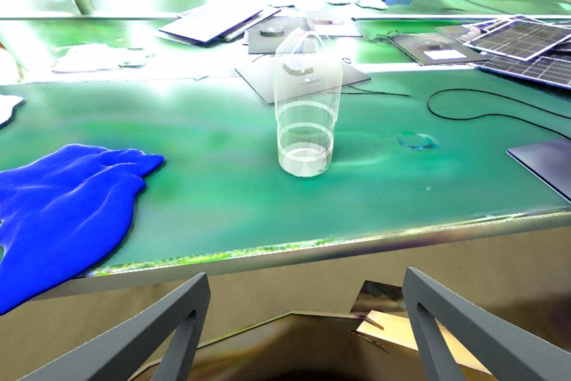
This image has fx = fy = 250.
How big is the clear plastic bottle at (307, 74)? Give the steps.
Real size ≈ 16.1 cm
Edges: (307, 10), (307, 176)
Size in the image = 176 - 10 = 166 px
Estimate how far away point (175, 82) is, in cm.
46.8
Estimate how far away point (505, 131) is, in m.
0.404
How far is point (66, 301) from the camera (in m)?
0.886
